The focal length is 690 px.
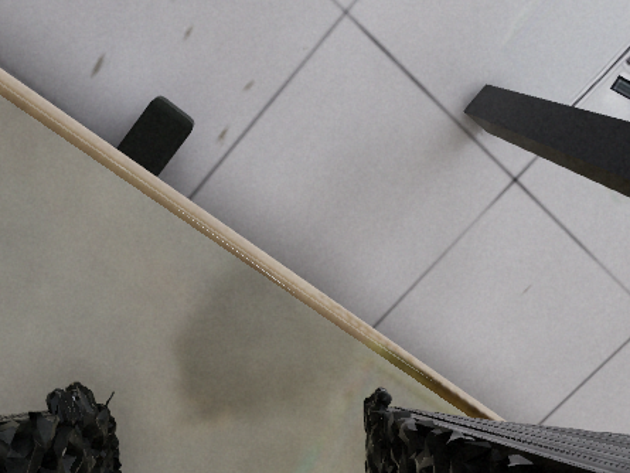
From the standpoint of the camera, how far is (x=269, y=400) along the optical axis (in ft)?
0.370

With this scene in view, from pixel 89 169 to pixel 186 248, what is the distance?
18 mm

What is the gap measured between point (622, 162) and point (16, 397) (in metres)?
0.489

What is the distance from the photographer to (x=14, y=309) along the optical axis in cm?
10.2

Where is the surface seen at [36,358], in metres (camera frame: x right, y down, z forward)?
(-0.043, 0.019, 0.105)

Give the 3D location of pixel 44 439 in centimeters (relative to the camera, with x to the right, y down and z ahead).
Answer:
(-2.9, 2.2, 7.3)

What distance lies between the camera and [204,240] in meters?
0.103

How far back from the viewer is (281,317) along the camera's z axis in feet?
0.355

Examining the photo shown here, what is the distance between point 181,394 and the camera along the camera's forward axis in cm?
11.0

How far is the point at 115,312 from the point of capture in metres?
0.105

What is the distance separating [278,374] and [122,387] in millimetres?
25

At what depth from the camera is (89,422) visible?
0.287 feet

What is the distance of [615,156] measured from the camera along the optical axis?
0.519m

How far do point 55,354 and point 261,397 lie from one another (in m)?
0.033

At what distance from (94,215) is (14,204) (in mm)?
11

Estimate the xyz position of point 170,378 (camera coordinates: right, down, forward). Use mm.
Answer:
(-23, 23, 109)

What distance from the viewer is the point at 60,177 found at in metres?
0.097

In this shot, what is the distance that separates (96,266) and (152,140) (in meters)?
0.704
